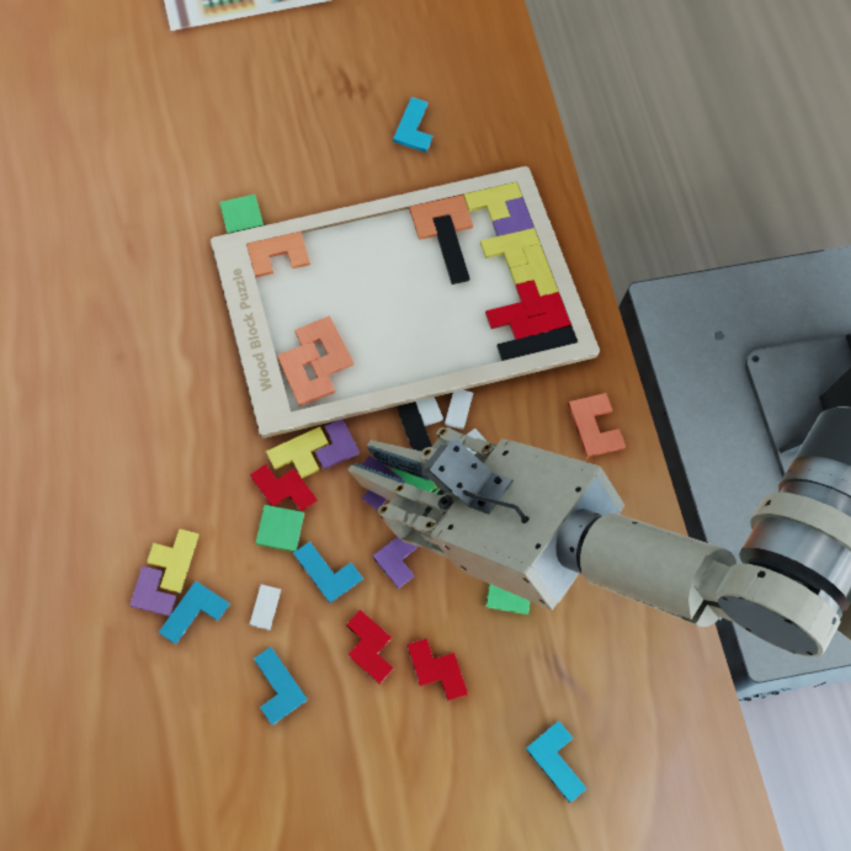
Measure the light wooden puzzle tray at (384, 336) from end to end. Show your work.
Real size ≈ 26.6 cm
Edges: (235, 338), (563, 258)
Size in the image = √((563 − 235)² + (338 − 258)²) = 338 px
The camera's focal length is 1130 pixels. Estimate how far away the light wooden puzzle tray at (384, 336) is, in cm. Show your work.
Depth = focal length × real size / size in the image = 1130 × 26.6 / 338 = 88.9 cm
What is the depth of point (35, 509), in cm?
83.3
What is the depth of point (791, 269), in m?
1.390
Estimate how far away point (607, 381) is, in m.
0.864
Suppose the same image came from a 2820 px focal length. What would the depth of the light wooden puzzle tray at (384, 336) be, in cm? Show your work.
Depth = focal length × real size / size in the image = 2820 × 26.6 / 338 = 221.9 cm
